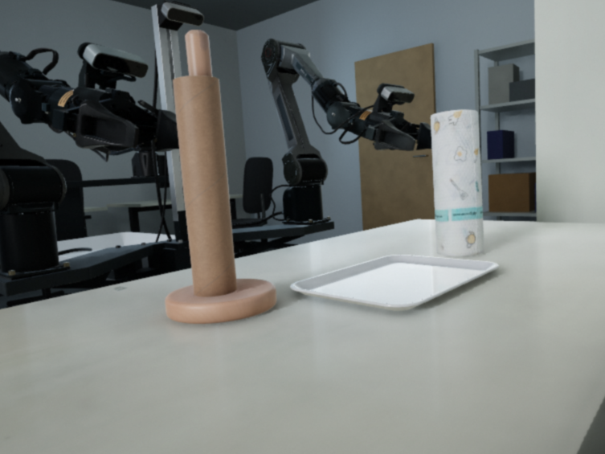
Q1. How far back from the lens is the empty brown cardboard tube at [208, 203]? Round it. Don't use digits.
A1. fifty-three centimetres

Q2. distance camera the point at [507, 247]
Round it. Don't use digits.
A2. eighty-five centimetres

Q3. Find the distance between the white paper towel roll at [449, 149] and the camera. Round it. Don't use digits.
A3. seventy-eight centimetres

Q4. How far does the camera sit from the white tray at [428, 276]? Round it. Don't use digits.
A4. sixty-five centimetres

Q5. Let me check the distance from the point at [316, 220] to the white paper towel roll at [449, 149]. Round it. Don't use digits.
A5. forty-two centimetres

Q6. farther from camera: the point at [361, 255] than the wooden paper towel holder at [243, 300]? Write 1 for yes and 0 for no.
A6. 1

